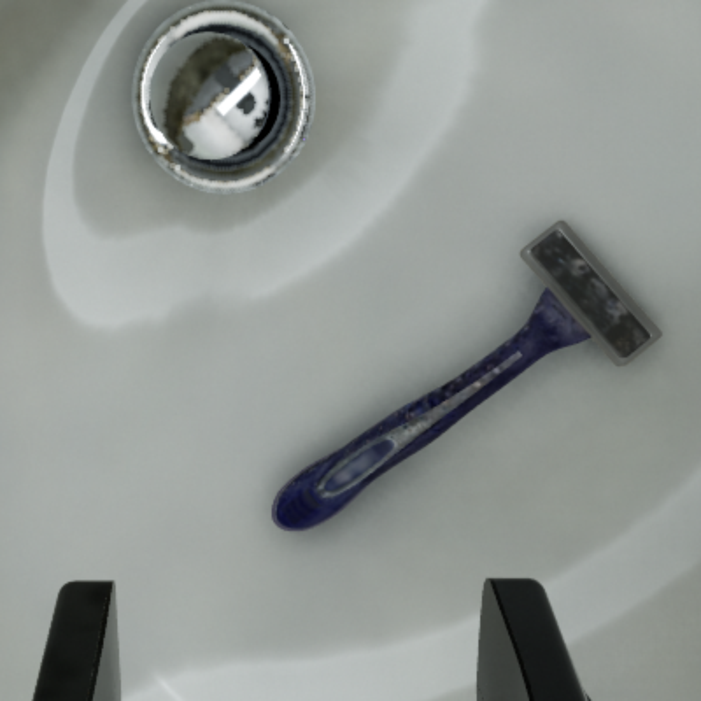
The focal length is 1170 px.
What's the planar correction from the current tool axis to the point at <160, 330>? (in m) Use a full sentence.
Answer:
In the gripper's own frame, pointing the fingers straight at the point at <160, 330> calls for a shift of 0.035 meters to the left and 0.045 meters down.
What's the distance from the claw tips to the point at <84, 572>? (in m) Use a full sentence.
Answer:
The distance separating the point at <84, 572> from the fingertips is 0.241 meters.
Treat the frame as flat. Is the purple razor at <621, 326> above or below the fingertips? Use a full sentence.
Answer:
In the frame, the purple razor at <621, 326> is above the fingertips.
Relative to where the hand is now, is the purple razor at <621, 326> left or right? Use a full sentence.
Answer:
To center on the purple razor, the arm must translate right.
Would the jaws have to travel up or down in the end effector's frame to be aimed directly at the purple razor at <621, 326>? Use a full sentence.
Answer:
To aim directly at the purple razor at <621, 326>, the end effector must shift, in its own frame, down.
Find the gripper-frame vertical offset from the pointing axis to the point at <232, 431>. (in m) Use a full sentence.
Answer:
In the gripper frame, the vertical correction needed to align with the point at <232, 431> is 0.075 meters down.
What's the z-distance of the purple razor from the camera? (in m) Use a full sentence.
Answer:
The camera is separated from the purple razor by 0.323 meters.
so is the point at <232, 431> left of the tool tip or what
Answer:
yes
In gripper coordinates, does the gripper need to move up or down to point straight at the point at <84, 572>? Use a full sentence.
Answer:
To aim directly at the point at <84, 572>, the end effector must shift, in its own frame, down.
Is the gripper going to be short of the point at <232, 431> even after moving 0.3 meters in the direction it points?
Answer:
no
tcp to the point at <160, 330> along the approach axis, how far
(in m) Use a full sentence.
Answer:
For the fingertips to be even with the point at <160, 330>, the arm must advance 0.219 meters.
